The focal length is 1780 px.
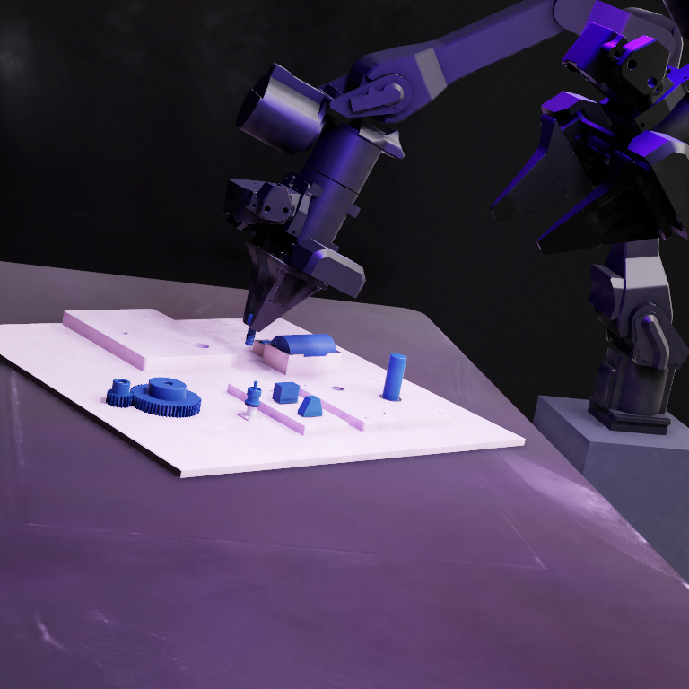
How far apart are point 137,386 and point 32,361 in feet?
0.375

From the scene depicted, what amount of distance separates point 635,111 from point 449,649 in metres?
0.370

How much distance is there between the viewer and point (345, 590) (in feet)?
4.061

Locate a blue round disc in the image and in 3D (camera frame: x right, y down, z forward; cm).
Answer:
(144,398), at (-17.1, 4.6, 152.4)

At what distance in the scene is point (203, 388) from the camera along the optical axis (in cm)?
162.0

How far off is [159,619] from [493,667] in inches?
8.62

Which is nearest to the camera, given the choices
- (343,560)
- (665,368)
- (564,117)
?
(564,117)

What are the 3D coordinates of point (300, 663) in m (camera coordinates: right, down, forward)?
(-0.027, 0.199, 1.113)

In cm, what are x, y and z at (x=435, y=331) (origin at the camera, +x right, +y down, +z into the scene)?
(10.3, -1.5, 200.9)

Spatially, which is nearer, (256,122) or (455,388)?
(256,122)

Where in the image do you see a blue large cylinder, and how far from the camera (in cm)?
(304, 342), 172.1 cm

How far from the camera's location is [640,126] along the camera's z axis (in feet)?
3.681

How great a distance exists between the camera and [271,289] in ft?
5.349

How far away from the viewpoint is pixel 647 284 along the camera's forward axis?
171.2 cm

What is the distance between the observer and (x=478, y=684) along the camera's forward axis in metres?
1.128

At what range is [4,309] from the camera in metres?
1.781

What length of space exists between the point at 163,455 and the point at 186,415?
10.7 centimetres

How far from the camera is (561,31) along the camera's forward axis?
5.368 ft

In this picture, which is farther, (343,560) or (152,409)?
(152,409)

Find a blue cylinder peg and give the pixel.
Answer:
(396, 375)
